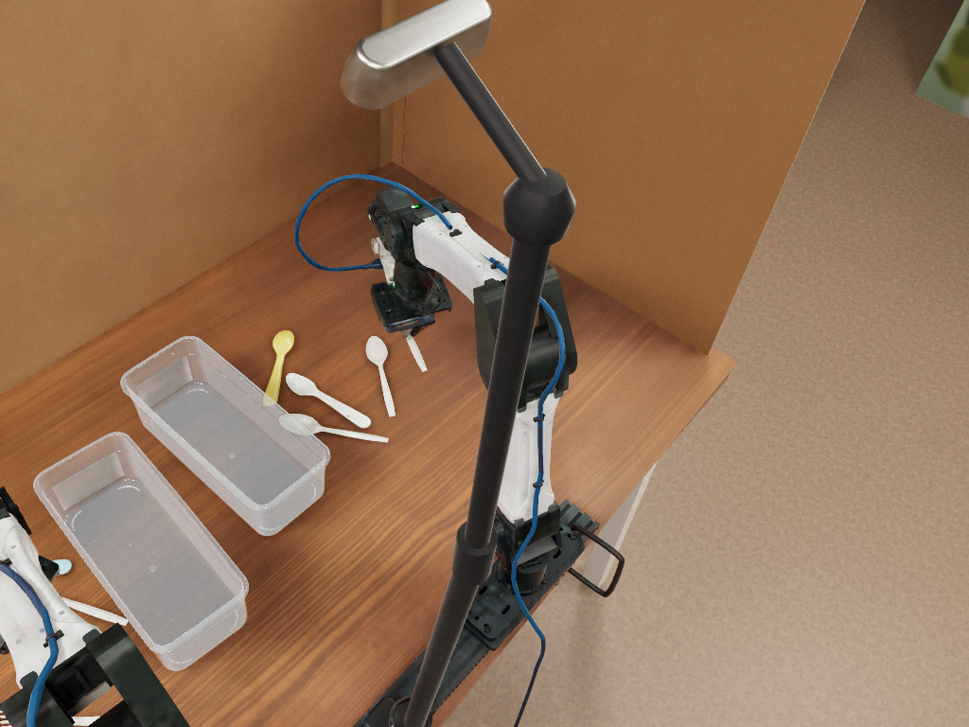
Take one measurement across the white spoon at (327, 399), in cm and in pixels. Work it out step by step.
Physical size ≈ 15.7 cm
Edges: (285, 377), (370, 422)
Size in pixels = √((370 - 285)² + (422 - 377)²) = 96 px
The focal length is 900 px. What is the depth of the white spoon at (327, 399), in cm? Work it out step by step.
Depth = focal length · physical size / size in pixels = 900 · 15.7 / 96 = 147.2 cm
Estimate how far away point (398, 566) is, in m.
1.240
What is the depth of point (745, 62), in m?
1.195
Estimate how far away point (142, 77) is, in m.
1.237
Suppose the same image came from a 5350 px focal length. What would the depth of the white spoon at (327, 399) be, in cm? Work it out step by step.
Depth = focal length · physical size / size in pixels = 5350 · 15.7 / 96 = 874.9 cm
